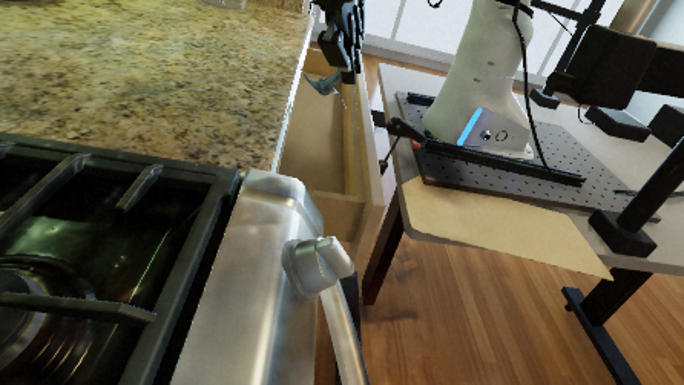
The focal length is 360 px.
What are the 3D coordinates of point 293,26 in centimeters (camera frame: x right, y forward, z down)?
(-11.3, 83.4, -40.6)

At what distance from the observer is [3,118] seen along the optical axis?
14.58 inches

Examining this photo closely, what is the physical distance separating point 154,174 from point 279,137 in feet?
0.538

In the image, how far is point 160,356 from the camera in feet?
0.752

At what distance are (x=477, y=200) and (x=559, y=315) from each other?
1323 mm

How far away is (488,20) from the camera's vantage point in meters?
0.526

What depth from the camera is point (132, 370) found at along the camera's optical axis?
0.699 feet

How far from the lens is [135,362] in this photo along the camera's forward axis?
216 mm

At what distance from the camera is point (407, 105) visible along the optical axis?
2.431 ft

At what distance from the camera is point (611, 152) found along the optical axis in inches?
32.63

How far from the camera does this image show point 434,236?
1.589 ft

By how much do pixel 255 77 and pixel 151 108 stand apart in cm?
17.8

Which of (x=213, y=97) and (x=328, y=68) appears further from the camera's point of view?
(x=328, y=68)

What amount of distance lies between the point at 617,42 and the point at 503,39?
17.54 inches

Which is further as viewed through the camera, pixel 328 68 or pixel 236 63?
pixel 328 68

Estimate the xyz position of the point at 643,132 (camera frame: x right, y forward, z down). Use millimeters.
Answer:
(813, 904, -166)

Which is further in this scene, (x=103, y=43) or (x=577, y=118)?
(x=577, y=118)
